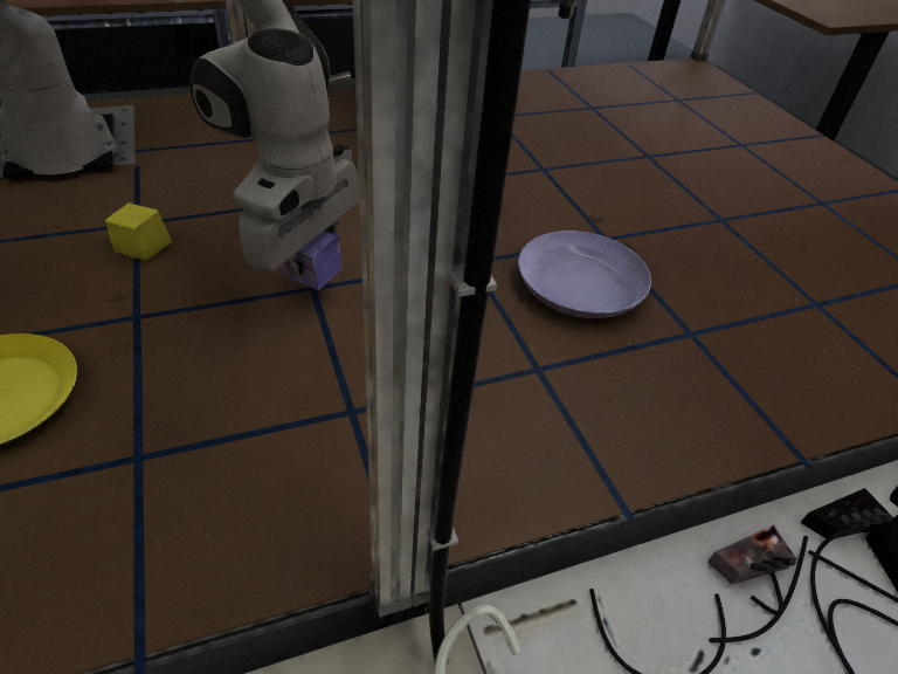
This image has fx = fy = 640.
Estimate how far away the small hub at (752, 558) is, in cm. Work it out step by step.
True span ≈ 8.6 cm
Edge pixels: (720, 574), (786, 543)
Span in the image = √((786 − 720)² + (574 − 543)²) = 73 px
Distance = focal length × true span / span in the image = 640 × 8.6 / 73 = 75.4 cm
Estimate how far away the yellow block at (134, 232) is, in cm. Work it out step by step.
True span ≈ 8.7 cm
Edge pixels: (113, 248), (160, 215)
Span in the image = √((160 − 113)² + (248 − 215)²) = 57 px
Distance = focal length × true span / span in the image = 640 × 8.7 / 57 = 97.7 cm
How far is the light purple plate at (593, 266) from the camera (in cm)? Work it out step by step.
True span ≈ 20.2 cm
Edge pixels: (519, 258), (648, 291)
Span in the image = √((648 − 519)² + (291 − 258)²) = 133 px
Distance = focal length × true span / span in the image = 640 × 20.2 / 133 = 97.2 cm
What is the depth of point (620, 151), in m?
1.343
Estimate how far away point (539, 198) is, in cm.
118.6
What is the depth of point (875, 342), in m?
0.953
